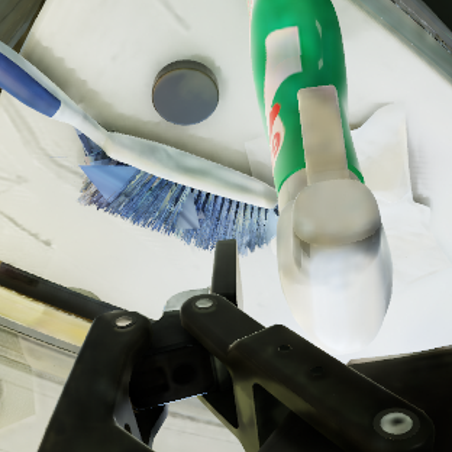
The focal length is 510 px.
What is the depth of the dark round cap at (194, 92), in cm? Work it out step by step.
True size: about 4.9 cm
Endpoints: (152, 92), (218, 92)
Apparent size = 218 - 152 = 66 px
Depth = focal length * true size / apparent size = 510 * 4.9 / 66 = 37.9 cm
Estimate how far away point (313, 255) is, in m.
0.121
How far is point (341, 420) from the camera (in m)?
0.071
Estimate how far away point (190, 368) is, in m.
0.108
